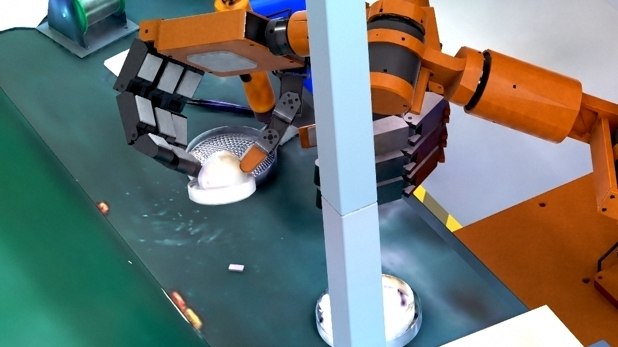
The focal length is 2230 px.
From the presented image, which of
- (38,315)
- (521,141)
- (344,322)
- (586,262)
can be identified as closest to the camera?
(344,322)

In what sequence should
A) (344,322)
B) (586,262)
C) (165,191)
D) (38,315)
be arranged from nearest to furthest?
(344,322), (38,315), (165,191), (586,262)

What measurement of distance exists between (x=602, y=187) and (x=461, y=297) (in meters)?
0.270

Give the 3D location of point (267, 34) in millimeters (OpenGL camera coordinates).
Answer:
(-46, 153, -2431)

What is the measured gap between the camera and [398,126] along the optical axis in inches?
96.81

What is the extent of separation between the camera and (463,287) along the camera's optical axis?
2518 mm

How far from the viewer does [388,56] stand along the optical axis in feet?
7.551

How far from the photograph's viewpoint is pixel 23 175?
2.736 meters

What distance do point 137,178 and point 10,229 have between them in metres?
0.170

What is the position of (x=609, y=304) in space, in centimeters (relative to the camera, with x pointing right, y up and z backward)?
(41.9, -18.3, -309.8)

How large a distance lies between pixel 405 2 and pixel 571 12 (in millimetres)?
1952

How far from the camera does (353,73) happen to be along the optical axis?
188.3 centimetres

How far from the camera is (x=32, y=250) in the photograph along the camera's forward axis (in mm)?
2621

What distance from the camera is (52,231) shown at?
104.17 inches

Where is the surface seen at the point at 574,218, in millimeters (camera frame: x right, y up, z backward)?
(387, -66, -3249)

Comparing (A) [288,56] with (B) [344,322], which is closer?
(B) [344,322]

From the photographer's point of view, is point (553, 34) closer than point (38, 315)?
No

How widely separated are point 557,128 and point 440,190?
1.486m

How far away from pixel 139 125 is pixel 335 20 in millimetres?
675

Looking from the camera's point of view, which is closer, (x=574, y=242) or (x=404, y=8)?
(x=404, y=8)

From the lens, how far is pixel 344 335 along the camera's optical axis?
206.8 cm

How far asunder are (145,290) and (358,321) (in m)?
0.552

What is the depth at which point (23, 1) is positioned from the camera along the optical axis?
3037 millimetres
